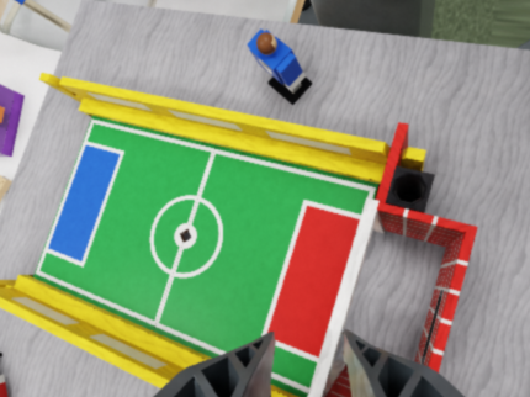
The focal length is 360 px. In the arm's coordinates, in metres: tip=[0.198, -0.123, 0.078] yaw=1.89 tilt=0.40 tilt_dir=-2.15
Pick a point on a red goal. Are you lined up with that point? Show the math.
Red goal: at (399, 202)
Spot straight below the gripper: (329, 339)
Gap right in the image ≈ 0.031 m
Gap up in the image ≈ 0.062 m
Image right, in the arm's axes = (cos(yaw), sin(yaw)) = (cos(1.89), sin(1.89)) = (-0.314, 0.949)
Image up, in the arm's axes = (-sin(yaw), cos(yaw)) = (-0.949, -0.314)
Move = gap right × image right + gap up × image up = 0.031 × (-0.314, 0.949) + 0.062 × (-0.949, -0.314) = (-0.069, 0.010) m
New position = tip + move = (0.198, -0.123) + (-0.069, 0.010) = (0.129, -0.113) m
Length of the move = √((-0.069)² + 0.010²) = 0.070 m
Lined up (within 0.02 m)? 0.070 ≥ 0.02, so no
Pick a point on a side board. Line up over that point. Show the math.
Side board: at (88, 324)
Spot straight below the gripper: (329, 339)
Gap right in the image ≈ -0.173 m
Gap up in the image ≈ -0.004 m
Image right, in the arm's axes = (cos(yaw), sin(yaw)) = (cos(1.89), sin(1.89)) = (-0.314, 0.949)
Image up, in the arm's axes = (-sin(yaw), cos(yaw)) = (-0.949, -0.314)
Move = gap right × image right + gap up × image up = -0.173 × (-0.314, 0.949) + (-0.004) × (-0.949, -0.314) = (0.058, -0.163) m
New position = tip + move = (0.198, -0.123) + (0.058, -0.163) = (0.256, -0.286) m
Length of the move = √(0.058² + (-0.163)²) = 0.173 m
Lined up before the move (within 0.02 m)? 0.173 ≥ 0.02, so no
